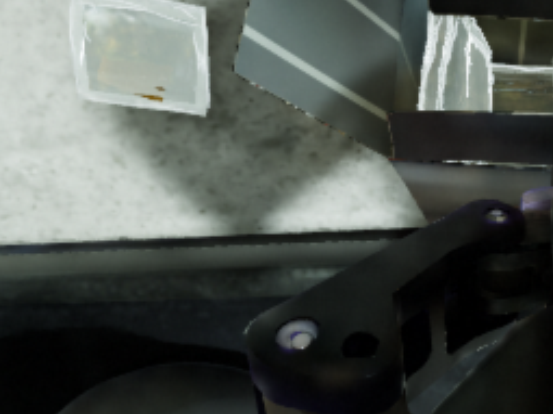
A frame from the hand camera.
Q: Relative to the camera, is the wrapped tea bag at (131, 31) farther off than pixel (421, 16)?
A: Yes.
Q: Need depth of pixel (434, 246) from the camera. Answer in inches. A rough figure will do. Number only.
A: 4
Q: What is the depth value of pixel (389, 118) (inches)? A rough figure will do. Number only.
A: 6
Q: Looking at this photo, what's the depth of pixel (209, 298) (inches)? A rough figure will do. Number only.
A: 14
Q: Say the depth of pixel (31, 250). Answer in inches. A rough figure will do. Number only.
A: 19
Q: how far away is pixel (148, 174) from the camera in this shot
Answer in inches. A rough figure will do. Number only.
A: 16
